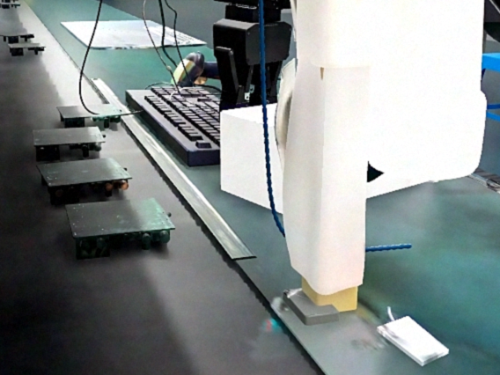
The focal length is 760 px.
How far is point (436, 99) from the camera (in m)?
0.493
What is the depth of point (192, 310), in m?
0.572
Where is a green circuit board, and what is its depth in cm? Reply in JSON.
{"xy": [130, 221], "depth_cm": 69.5}
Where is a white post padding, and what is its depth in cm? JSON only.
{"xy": [327, 174], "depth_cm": 52.1}
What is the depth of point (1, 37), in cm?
242.9
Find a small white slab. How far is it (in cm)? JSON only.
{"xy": [408, 338], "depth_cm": 51.1}
